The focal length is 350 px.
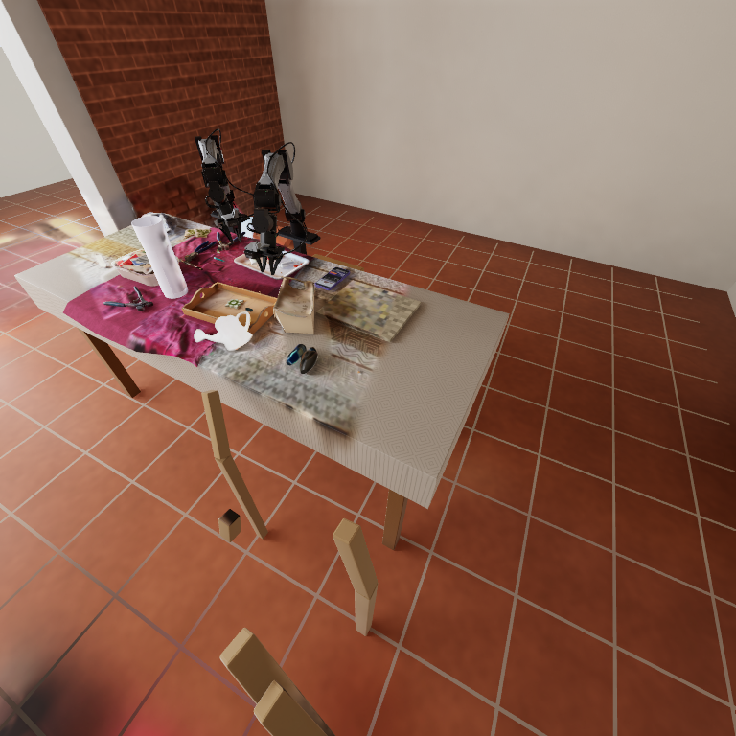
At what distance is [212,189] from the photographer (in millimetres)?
1288

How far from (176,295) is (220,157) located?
26.61 inches

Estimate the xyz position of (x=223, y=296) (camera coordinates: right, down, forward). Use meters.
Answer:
(-0.552, -0.273, 1.323)

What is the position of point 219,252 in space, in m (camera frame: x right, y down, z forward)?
(-0.674, -0.526, 1.573)

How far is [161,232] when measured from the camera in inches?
46.03

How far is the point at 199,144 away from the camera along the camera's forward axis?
4.651 ft

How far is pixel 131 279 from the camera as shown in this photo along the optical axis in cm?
140.3

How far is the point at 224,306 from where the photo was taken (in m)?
1.280

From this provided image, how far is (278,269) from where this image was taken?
1467 mm

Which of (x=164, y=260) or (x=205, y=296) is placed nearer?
(x=164, y=260)

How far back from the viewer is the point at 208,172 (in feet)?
4.347

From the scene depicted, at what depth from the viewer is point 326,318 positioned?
1.243 meters

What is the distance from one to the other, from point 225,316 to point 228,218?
0.438 m

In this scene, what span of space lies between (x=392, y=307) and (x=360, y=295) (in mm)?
138

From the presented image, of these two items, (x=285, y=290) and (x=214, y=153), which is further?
(x=214, y=153)

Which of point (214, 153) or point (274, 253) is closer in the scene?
point (274, 253)

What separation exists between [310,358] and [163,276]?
67.9 centimetres

